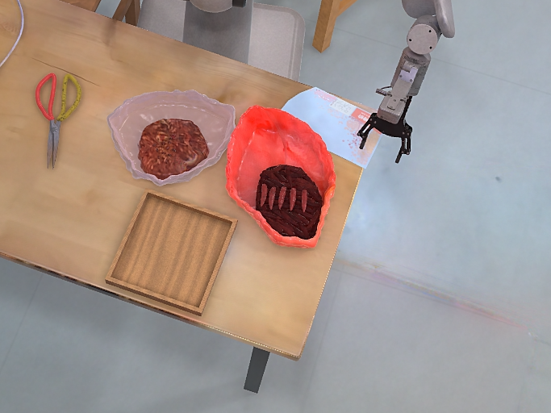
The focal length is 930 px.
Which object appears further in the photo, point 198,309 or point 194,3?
point 194,3

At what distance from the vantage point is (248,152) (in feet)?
6.538

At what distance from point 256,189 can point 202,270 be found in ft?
0.693

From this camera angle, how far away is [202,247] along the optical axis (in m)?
1.898

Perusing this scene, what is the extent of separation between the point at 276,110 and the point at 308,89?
12.5cm

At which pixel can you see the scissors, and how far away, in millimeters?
(52,142), 1963 millimeters

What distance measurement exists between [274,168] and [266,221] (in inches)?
4.72

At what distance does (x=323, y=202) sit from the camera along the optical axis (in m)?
1.960

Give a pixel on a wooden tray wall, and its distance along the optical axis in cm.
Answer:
(231,219), 190.8 cm

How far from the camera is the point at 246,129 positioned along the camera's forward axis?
6.500 ft

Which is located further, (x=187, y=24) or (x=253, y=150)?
(x=187, y=24)

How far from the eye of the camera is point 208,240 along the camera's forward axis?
74.98 inches

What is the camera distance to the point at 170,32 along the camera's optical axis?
8.672 feet

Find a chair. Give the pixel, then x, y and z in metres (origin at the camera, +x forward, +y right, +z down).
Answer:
(335, 4), at (2.761, 0.177, -0.599)

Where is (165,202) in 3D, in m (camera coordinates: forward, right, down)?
(1.930, -0.226, -0.009)

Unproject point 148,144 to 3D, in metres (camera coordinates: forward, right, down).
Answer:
(1.965, -0.265, -0.129)

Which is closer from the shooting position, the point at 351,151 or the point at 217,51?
the point at 351,151

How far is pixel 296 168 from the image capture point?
6.466 ft

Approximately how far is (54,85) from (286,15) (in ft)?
2.954

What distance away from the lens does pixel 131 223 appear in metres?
1.888

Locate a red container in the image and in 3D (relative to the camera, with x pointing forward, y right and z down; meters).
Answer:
[265,139], at (2.010, -0.023, -0.145)
